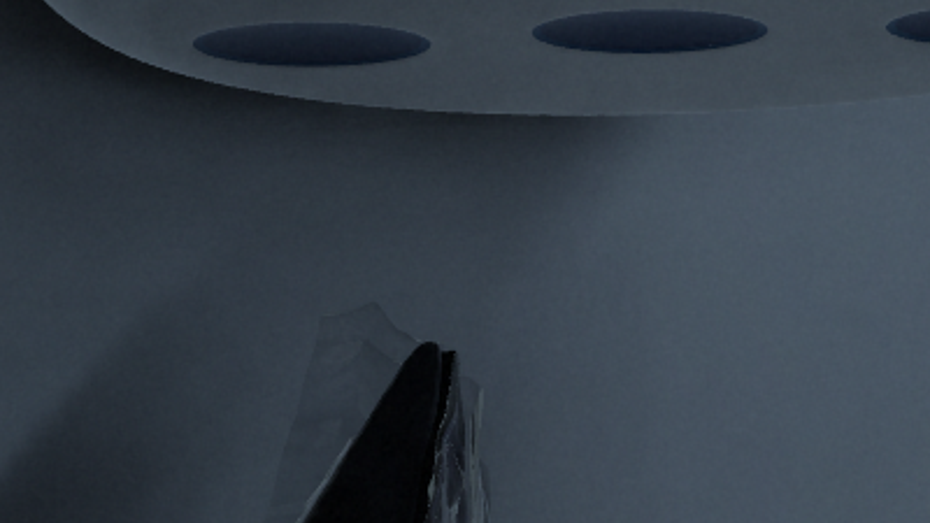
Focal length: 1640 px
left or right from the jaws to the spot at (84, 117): Left.
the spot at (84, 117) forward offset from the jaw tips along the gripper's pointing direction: 0.029 m.
